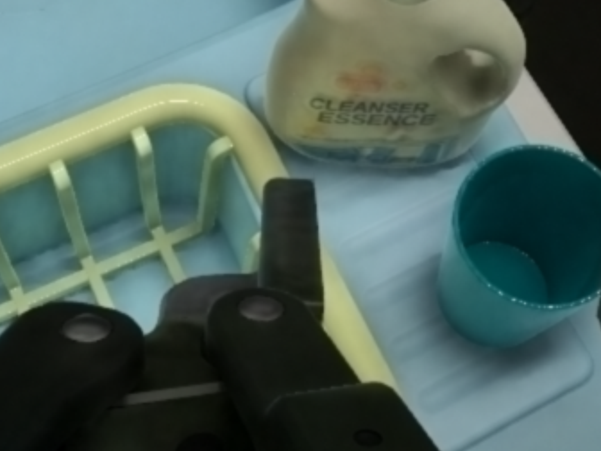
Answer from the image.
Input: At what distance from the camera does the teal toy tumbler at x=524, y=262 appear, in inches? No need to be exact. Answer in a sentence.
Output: In this image, the depth of the teal toy tumbler at x=524, y=262 is roughly 13 in.
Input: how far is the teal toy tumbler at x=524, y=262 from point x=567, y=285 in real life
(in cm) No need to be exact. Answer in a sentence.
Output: The straight-line distance between point x=567, y=285 and the teal toy tumbler at x=524, y=262 is 2 cm.
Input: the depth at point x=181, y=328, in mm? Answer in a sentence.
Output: Point x=181, y=328 appears at a camera distance of 129 mm.
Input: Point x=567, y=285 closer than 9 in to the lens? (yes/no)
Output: No.
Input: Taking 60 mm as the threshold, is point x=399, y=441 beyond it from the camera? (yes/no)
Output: Yes.
